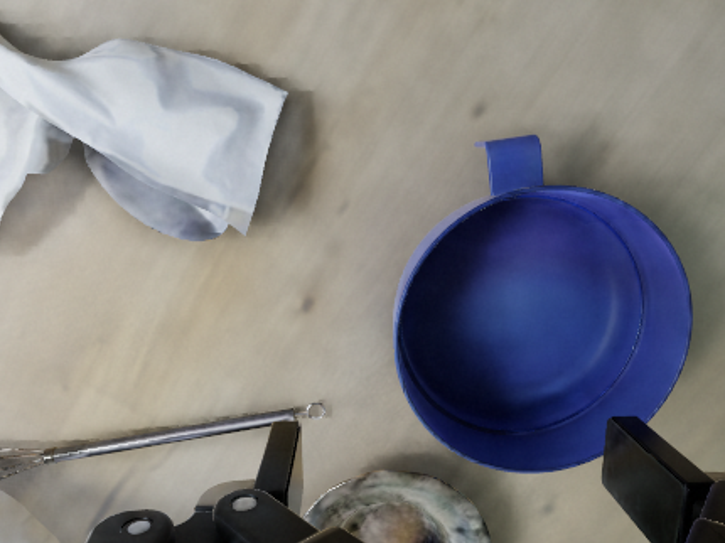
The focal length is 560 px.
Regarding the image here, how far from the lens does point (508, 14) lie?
229 millimetres

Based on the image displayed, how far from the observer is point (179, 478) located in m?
0.258

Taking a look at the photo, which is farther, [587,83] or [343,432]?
[343,432]

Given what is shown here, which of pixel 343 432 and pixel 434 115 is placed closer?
pixel 434 115

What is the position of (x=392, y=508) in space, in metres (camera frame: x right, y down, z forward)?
(0.014, 0.114, 0.260)

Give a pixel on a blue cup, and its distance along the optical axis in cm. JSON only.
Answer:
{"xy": [499, 311], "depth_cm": 24.2}

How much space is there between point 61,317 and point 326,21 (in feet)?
0.541

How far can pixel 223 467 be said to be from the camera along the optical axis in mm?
258

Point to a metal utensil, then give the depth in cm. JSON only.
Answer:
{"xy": [214, 427], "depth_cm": 24.5}

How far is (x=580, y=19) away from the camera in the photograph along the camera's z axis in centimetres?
22.9

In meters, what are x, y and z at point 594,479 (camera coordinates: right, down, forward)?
(0.112, 0.101, 0.263)

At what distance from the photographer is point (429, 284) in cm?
24.0

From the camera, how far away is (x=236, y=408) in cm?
25.3

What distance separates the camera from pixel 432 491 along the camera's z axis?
0.774 feet

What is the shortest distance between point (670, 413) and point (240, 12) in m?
0.254

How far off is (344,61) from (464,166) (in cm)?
6.3

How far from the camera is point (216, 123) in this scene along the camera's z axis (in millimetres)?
213

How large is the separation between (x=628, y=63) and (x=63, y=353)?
265mm
